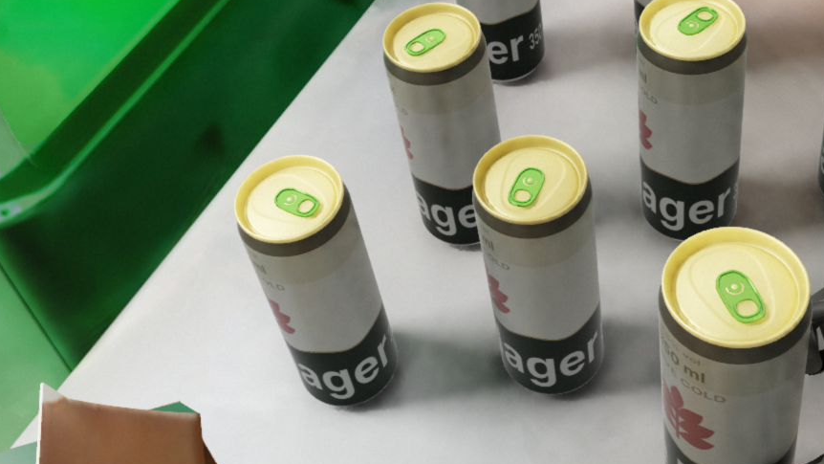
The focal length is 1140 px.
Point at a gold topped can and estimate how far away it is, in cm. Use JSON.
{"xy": [710, 439], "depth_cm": 45.8}
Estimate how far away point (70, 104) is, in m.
0.997
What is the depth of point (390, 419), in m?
0.629
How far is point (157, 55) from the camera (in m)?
1.052
